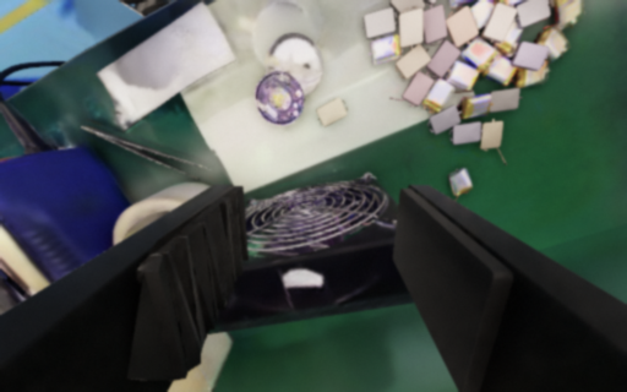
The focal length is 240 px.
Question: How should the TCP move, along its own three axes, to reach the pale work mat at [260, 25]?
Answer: left: 2.0 inches, then up: 4.2 inches, then forward: 6.2 inches

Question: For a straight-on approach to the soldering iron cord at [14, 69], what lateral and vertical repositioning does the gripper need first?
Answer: left: 10.6 inches, then up: 2.9 inches

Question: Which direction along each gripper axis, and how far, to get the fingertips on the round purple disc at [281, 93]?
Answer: left: 1.3 inches, then up: 2.1 inches, then forward: 5.7 inches

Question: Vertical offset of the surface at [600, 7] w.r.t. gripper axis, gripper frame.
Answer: up: 4.5 inches

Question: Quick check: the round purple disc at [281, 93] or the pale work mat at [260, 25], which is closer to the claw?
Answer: the round purple disc

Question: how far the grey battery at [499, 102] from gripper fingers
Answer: 8.6 inches

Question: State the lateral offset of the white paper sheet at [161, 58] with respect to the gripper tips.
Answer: left: 5.4 inches

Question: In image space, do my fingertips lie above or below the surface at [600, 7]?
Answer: below

